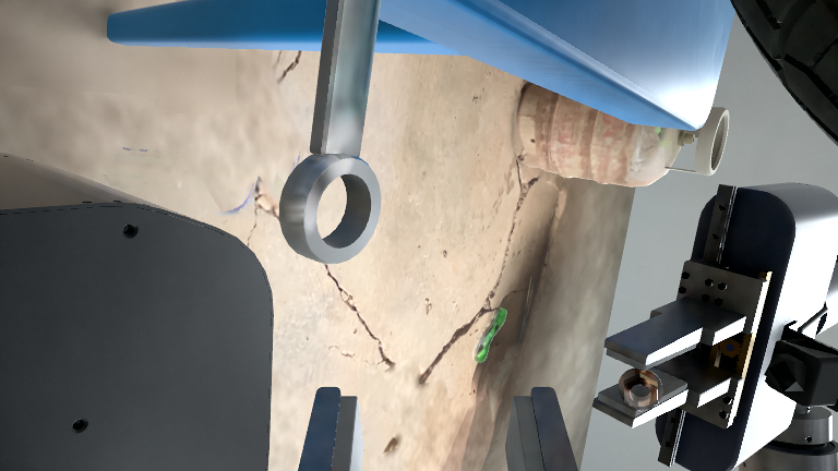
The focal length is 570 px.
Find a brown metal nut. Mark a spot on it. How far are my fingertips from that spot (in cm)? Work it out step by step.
Where the fingertips would meet: at (435, 420), depth ≈ 10.7 cm
Brown metal nut: at (653, 378), depth ≈ 22.8 cm
Ahead = object depth − fingertip depth = 22.8 − 10.7 = 12.1 cm
Right of the fingertips ≈ 9.1 cm
Down from the fingertips ≈ 2.3 cm
Straight-line distance = √(ahead² + right² + down²) = √(12.1² + 9.1² + 2.3²) = 15.3 cm
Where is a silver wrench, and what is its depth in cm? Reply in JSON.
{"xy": [300, 227], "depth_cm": 10.7}
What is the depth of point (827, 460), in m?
0.434
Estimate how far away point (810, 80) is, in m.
0.174
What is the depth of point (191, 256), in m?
0.498
